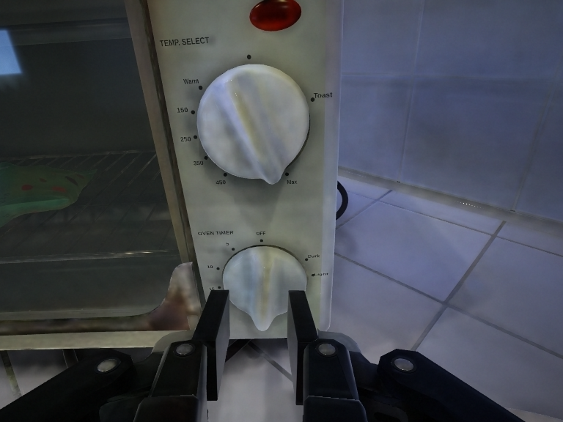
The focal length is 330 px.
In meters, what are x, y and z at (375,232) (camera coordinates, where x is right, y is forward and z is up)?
(0.087, 0.309, -0.020)

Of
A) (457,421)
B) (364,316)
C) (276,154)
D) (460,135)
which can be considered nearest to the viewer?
(457,421)

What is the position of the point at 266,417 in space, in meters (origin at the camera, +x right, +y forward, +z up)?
(-0.008, 0.164, -0.103)

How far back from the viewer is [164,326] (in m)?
0.170

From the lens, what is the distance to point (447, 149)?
338mm

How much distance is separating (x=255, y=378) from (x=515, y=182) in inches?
11.23

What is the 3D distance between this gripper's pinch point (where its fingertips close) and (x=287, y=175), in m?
0.057

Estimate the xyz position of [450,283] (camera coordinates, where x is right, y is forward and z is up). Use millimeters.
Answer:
(123, 246, -53)

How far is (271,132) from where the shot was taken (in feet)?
0.375

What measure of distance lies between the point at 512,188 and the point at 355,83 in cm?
19.0

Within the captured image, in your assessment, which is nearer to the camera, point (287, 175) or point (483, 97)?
point (287, 175)

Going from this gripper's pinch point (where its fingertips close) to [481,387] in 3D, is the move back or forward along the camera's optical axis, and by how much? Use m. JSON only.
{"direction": "forward", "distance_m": 0.041}

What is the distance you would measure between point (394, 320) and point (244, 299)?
4.49 inches

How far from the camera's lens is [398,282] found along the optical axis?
0.249m

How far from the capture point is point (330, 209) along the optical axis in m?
0.140

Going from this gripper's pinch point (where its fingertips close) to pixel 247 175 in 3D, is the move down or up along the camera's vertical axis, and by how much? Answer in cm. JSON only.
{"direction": "up", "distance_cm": 5.5}

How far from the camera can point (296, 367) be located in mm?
100

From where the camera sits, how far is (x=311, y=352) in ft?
0.290

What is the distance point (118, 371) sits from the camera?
0.079 meters

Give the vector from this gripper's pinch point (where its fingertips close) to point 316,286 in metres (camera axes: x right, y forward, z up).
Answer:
(0.026, 0.026, 0.005)

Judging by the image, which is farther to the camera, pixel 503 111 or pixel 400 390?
pixel 503 111

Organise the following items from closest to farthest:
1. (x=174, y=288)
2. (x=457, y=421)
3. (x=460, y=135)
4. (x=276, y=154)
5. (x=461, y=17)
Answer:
(x=457, y=421)
(x=276, y=154)
(x=174, y=288)
(x=461, y=17)
(x=460, y=135)

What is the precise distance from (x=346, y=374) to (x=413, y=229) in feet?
0.840

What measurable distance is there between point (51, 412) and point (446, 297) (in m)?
0.234

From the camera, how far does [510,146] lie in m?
0.301

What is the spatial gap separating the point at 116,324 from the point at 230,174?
4.19 inches

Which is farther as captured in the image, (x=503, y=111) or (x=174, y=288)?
(x=503, y=111)
